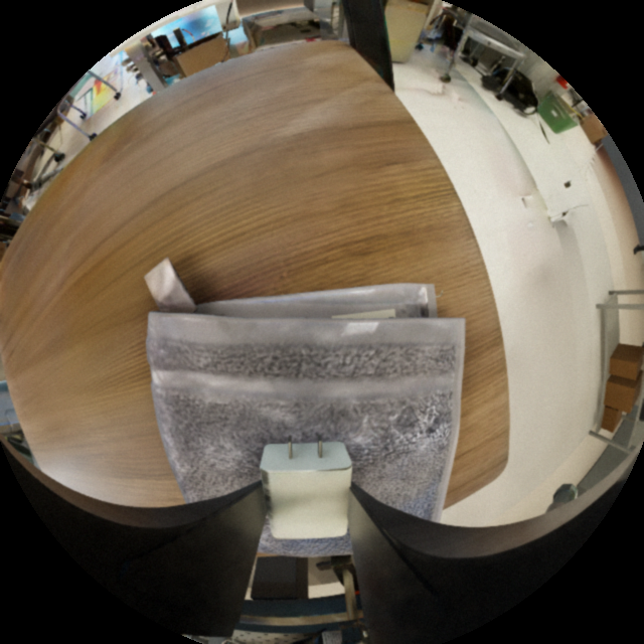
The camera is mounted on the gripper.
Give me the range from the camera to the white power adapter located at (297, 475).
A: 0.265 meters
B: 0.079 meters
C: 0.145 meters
B: 0.079 meters
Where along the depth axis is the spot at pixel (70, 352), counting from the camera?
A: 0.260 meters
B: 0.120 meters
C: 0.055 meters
B: 0.120 meters
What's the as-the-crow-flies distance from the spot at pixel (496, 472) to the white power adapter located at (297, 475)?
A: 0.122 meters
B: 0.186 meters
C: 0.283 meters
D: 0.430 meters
B: 0.186 meters
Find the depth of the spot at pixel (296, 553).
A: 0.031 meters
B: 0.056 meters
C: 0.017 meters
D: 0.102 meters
D: 0.102 meters
